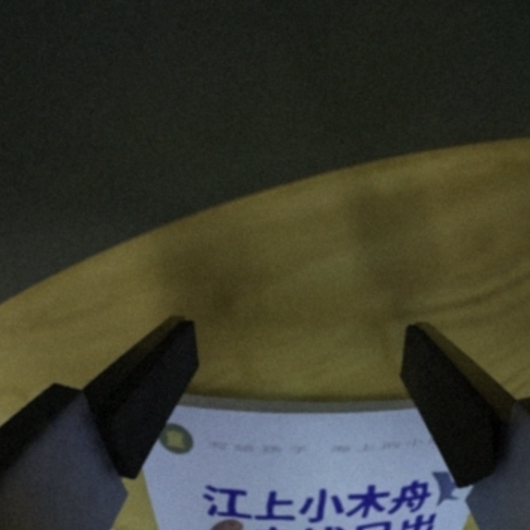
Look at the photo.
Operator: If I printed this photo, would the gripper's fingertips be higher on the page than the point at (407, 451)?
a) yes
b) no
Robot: a) yes
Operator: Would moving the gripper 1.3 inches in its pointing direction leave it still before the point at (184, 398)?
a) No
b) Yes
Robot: a) No
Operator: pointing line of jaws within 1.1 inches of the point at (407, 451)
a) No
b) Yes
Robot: a) No
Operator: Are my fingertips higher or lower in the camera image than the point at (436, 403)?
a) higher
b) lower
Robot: a) higher
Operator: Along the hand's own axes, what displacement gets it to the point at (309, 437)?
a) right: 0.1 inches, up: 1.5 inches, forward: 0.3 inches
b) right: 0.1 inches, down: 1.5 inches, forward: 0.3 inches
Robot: b) right: 0.1 inches, down: 1.5 inches, forward: 0.3 inches
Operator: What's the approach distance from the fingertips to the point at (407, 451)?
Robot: 0.2 inches
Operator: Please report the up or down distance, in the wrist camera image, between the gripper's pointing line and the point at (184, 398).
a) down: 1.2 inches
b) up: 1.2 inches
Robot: a) down: 1.2 inches
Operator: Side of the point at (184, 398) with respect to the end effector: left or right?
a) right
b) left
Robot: b) left
